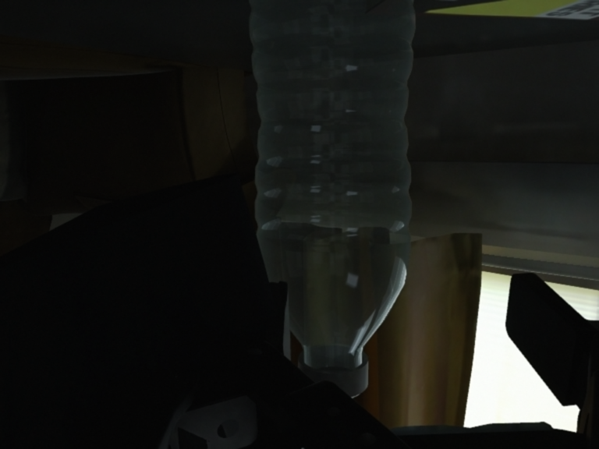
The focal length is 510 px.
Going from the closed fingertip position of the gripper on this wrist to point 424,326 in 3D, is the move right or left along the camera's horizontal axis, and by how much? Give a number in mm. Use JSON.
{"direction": "right", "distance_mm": 186}

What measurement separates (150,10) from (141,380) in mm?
337

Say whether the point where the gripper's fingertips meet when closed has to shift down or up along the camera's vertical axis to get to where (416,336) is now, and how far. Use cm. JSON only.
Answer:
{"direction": "down", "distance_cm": 16.9}

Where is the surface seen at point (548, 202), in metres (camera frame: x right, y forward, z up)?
(0.429, 0.876, 0.038)

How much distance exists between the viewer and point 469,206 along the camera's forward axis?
96.5 cm

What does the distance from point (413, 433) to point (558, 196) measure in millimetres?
882

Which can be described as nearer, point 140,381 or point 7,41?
point 140,381

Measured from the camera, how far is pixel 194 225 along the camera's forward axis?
0.12 metres

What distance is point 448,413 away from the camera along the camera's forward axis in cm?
96.1

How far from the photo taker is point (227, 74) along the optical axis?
33.50 inches

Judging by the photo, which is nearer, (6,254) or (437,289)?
(6,254)

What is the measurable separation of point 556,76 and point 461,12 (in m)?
0.68

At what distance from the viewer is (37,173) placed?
1090mm

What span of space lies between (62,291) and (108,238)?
0.046 ft

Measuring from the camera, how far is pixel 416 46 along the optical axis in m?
0.55

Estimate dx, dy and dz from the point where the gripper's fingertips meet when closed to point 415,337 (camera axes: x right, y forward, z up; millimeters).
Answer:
(168, 707, -170)

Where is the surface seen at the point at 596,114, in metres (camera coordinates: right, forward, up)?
(0.509, 0.873, 0.188)

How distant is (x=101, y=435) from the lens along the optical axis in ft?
0.30

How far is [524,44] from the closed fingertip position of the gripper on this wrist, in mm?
486

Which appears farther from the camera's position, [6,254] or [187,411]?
[6,254]

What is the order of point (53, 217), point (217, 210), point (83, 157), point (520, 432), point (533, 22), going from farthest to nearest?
point (53, 217)
point (83, 157)
point (533, 22)
point (217, 210)
point (520, 432)

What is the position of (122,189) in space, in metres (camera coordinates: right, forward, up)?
(-0.327, 0.939, 0.065)

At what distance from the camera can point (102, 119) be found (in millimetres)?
915

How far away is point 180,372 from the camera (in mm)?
110

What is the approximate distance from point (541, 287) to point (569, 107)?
88.0 cm

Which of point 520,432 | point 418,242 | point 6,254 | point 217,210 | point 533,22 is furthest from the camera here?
point 418,242

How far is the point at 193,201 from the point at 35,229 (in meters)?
1.28
